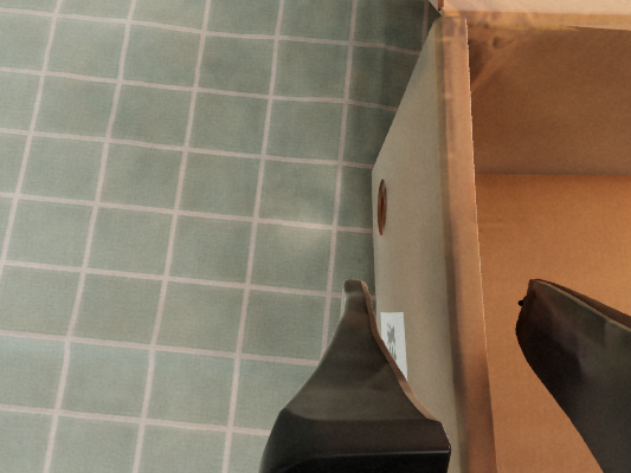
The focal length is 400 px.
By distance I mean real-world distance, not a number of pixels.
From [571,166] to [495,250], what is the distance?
0.062 metres

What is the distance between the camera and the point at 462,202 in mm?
106

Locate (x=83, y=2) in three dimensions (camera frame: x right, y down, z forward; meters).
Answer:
(-0.148, -0.149, 0.250)

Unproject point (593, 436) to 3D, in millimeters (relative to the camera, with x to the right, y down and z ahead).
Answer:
(66, 48, 96)

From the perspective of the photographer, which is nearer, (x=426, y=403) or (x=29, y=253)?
(x=426, y=403)

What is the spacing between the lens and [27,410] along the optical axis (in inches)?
8.30

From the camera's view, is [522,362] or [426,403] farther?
[522,362]

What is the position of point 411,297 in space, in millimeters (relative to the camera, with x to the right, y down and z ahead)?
(35, 22, 147)

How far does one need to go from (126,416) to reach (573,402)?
8.22 inches

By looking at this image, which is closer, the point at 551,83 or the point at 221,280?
the point at 551,83

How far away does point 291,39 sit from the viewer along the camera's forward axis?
0.819 feet

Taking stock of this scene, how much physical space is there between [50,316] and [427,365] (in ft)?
0.674

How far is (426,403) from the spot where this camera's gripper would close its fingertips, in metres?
0.035

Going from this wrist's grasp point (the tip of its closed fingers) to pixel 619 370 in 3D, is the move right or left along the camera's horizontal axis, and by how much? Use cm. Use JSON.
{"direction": "right", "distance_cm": 2.8}

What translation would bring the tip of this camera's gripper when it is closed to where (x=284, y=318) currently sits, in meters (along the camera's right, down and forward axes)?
(-0.056, 0.025, 0.101)

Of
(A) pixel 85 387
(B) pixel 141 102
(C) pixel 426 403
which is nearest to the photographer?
(C) pixel 426 403

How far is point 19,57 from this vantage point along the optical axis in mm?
243

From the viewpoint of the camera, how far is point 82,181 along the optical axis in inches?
9.15

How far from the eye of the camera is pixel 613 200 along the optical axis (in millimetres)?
239

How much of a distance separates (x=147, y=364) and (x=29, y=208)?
11.5cm

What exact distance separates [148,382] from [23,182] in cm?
13.9

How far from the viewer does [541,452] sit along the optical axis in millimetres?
214

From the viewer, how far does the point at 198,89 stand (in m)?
0.245

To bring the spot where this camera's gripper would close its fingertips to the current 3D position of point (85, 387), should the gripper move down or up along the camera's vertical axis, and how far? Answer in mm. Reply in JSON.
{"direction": "down", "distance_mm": 62}

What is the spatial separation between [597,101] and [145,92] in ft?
0.769

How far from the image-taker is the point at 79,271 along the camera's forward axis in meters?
0.225

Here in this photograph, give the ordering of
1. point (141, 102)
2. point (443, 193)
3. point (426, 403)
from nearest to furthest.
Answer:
point (443, 193)
point (426, 403)
point (141, 102)
